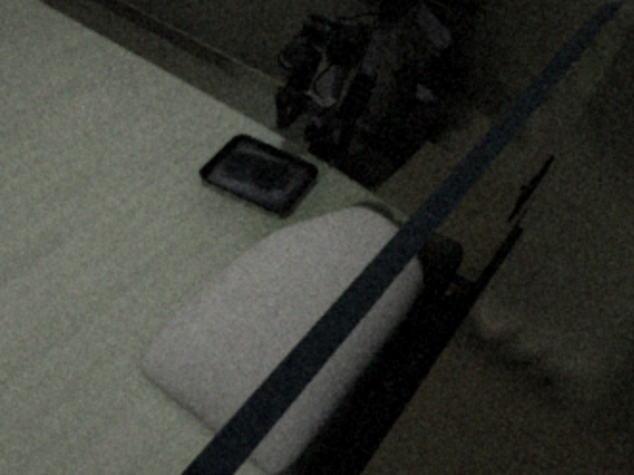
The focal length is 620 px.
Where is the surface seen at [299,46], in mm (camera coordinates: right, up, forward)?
(-41, 445, 1452)

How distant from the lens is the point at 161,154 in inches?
62.12

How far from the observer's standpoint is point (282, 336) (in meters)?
1.117

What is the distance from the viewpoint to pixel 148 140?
63.20 inches

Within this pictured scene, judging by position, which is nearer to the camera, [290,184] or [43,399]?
[43,399]

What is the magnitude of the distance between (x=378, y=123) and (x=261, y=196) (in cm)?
115.7

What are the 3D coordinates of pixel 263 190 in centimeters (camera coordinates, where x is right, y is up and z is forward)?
(-13.4, 11.6, 153.8)

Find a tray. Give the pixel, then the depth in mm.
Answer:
(236,173), 1565 mm

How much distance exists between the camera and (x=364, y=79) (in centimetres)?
213.3

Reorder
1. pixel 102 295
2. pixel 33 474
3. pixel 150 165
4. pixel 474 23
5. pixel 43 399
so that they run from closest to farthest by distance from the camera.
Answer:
pixel 33 474 → pixel 43 399 → pixel 102 295 → pixel 150 165 → pixel 474 23

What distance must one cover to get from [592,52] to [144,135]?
1185 mm

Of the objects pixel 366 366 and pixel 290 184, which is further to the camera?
pixel 290 184

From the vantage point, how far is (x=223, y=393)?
1080 mm

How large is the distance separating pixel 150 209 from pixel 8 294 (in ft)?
1.194

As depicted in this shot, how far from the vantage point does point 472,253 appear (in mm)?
1769

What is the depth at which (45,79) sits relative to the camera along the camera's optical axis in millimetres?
1715

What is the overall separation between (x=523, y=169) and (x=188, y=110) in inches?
40.58

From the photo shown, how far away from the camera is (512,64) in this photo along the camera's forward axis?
6.910 feet
